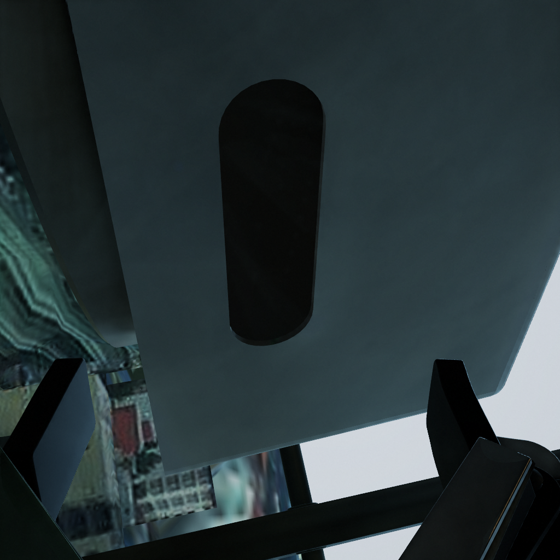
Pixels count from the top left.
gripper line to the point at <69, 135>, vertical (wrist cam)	up by 5.3 cm
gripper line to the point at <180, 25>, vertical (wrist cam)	up by 8.3 cm
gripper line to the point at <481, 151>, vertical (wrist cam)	up by 4.3 cm
